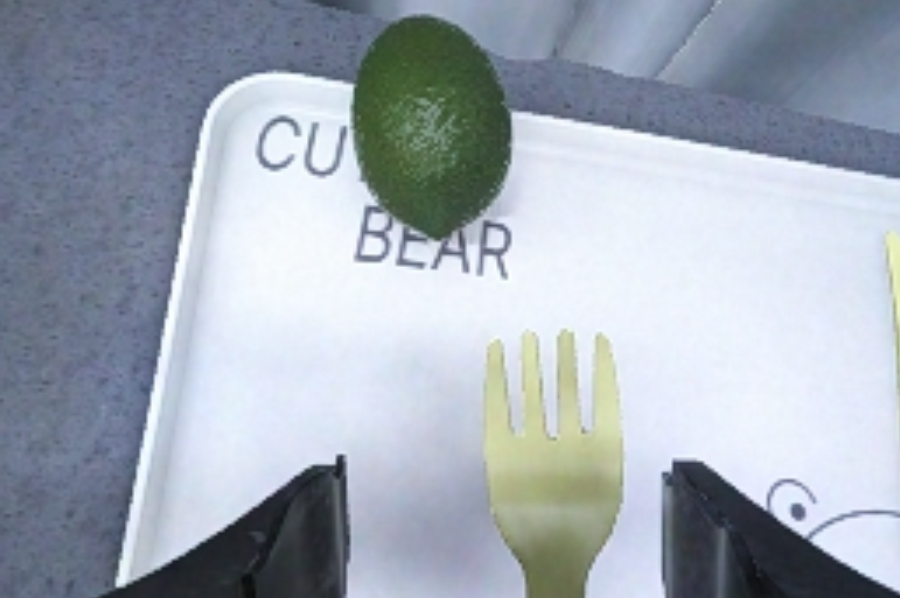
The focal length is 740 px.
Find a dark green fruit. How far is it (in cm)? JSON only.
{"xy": [400, 131], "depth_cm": 26.7}
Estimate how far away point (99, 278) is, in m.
0.287
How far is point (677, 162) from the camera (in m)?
0.357
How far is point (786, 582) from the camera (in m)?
0.069
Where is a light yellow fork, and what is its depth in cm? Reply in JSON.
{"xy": [555, 512], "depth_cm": 14.7}
